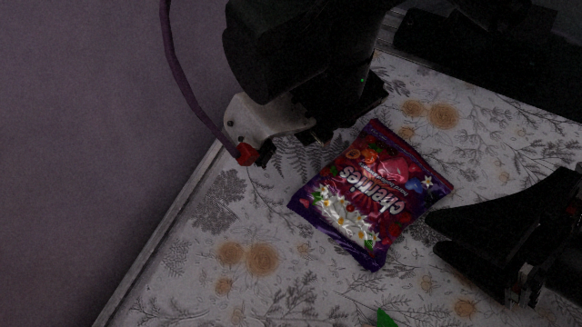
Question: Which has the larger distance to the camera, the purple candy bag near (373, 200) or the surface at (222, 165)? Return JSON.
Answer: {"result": "surface at (222, 165)"}

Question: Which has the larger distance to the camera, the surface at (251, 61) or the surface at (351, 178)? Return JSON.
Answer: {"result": "surface at (351, 178)"}

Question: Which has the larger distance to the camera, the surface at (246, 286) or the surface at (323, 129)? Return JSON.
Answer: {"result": "surface at (246, 286)"}

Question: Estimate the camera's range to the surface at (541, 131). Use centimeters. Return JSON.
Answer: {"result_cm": 47.7}

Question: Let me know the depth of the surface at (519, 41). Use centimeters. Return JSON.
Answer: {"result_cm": 51.5}

